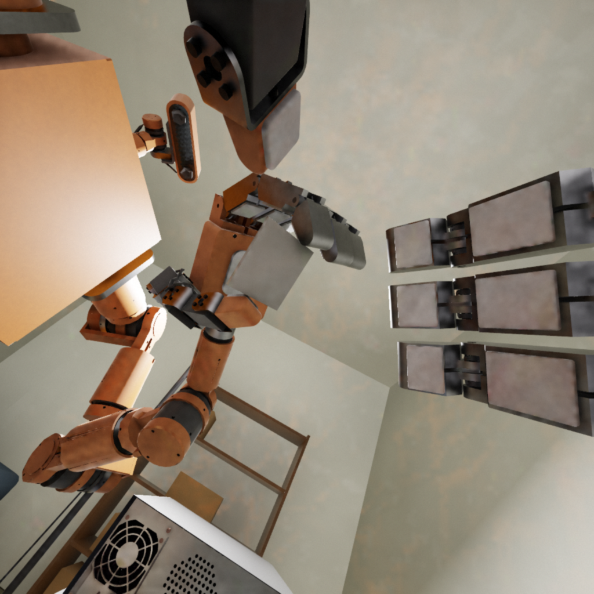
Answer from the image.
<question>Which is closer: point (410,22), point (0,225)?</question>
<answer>point (0,225)</answer>
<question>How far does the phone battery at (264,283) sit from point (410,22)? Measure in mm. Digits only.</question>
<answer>1412</answer>
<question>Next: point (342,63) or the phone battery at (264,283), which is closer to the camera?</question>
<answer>phone battery at (264,283)</answer>
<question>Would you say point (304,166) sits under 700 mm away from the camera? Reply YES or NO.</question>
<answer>NO</answer>
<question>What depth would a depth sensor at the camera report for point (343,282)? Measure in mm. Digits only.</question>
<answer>2089</answer>
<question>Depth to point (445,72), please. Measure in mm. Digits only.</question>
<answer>1080</answer>
